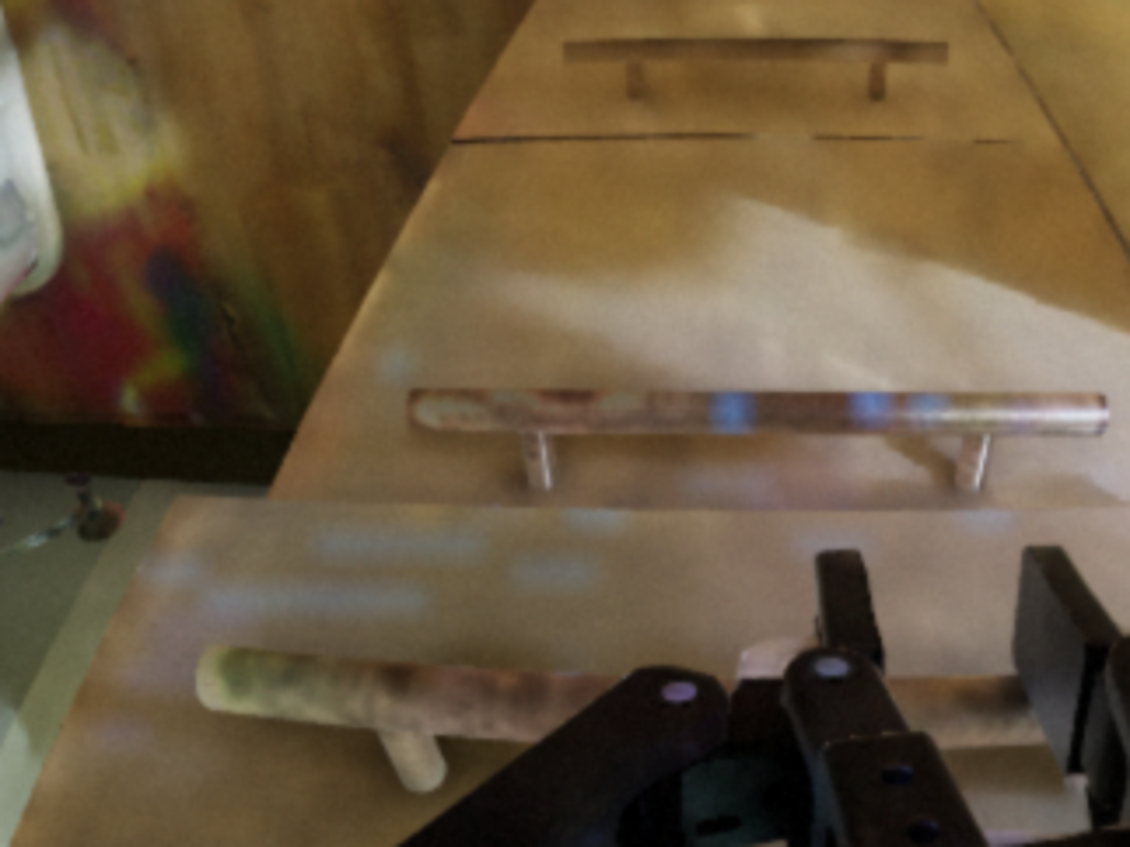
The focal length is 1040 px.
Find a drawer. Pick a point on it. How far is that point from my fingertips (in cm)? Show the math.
Where the fingertips would meet: at (934, 597), depth ≈ 16.5 cm
Drawer: at (739, 47), depth ≈ 50.0 cm
Ahead = object depth − fingertip depth = 50.0 − 16.5 = 33.5 cm
Right of the fingertips ≈ -1.8 cm
Down from the fingertips ≈ -20.1 cm
Total distance = √(ahead² + right² + down²) = √(33.5² + (-1.8)² + (-20.1)²) = 39.1 cm
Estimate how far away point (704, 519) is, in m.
0.234
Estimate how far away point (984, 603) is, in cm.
21.1
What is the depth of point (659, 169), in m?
0.457
